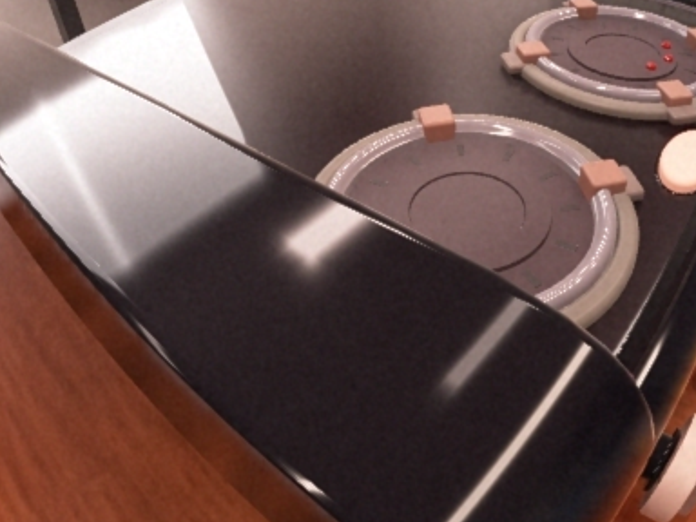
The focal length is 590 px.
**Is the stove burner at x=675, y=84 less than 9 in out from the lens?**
Yes

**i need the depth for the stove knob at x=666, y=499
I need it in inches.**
4.3 in

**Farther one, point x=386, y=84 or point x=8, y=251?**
Point x=8, y=251

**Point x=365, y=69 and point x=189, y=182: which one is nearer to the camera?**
Point x=189, y=182

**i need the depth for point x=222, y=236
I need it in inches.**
3.9 in

